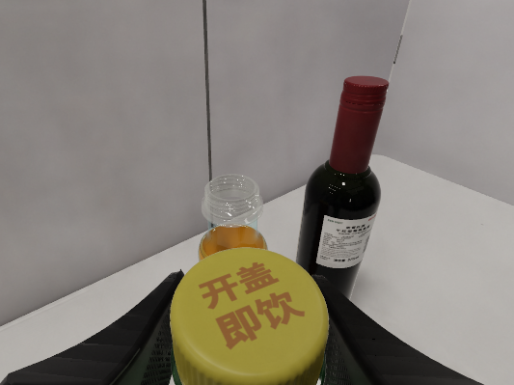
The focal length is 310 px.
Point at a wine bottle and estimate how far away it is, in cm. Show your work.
Position in the image: (349, 219)
Edge pixels: (307, 182), (379, 204)
Size in pixels = sqrt((379 - 307)^2 + (204 - 182)^2) = 75 px
Actual size ≈ 5.8 cm
Distance = focal length * actual size / size in pixels = 310 * 5.8 / 75 = 24.0 cm
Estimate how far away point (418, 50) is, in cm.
51.5
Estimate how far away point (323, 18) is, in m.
0.401
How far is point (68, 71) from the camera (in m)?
0.258
